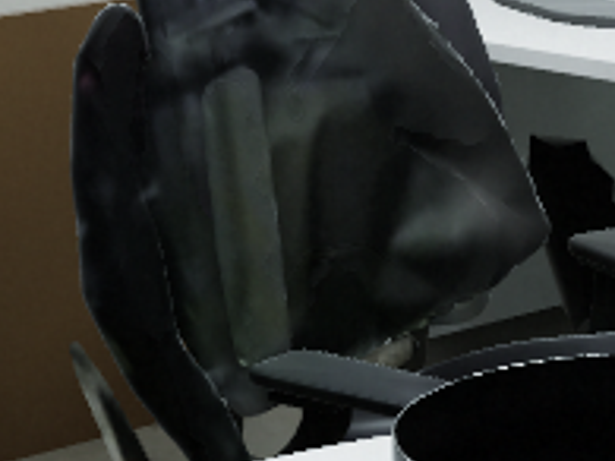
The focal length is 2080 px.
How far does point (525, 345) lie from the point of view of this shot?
244 cm
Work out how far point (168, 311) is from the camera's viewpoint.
221 cm
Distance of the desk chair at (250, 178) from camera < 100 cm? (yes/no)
No
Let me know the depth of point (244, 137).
221 cm
